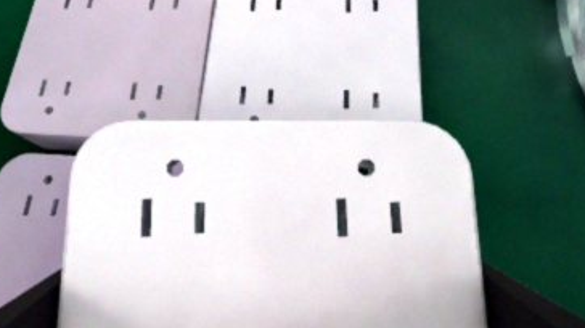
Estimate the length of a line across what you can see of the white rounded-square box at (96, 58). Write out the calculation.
Real size ≈ 9.4 cm
Endpoints: (16, 58), (206, 58)
Apparent size = 206 − 16 = 190 px
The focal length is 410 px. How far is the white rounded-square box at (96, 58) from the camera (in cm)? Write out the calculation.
Distance from the camera = focal length × real size ÷ apparent size = 410 × 9.4 ÷ 190 = 20.3 cm
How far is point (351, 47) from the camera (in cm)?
18.2
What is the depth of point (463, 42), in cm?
20.4
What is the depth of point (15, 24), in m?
0.237
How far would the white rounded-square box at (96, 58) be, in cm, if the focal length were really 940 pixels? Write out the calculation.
Distance from the camera = focal length × real size ÷ apparent size = 940 × 9.4 ÷ 190 = 46.5 cm
